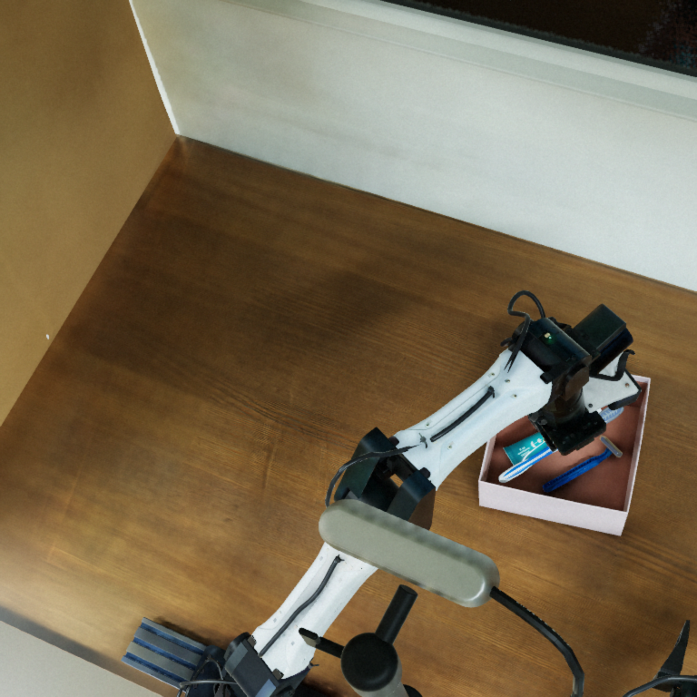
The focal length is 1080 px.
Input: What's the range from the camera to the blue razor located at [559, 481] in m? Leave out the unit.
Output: 1.45
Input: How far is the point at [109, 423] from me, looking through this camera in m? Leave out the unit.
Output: 1.58
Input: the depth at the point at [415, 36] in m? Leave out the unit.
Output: 1.38
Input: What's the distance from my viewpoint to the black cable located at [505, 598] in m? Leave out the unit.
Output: 0.49
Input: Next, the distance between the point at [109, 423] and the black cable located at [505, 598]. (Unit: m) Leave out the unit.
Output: 1.17
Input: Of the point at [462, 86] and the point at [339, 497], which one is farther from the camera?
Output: point at [462, 86]
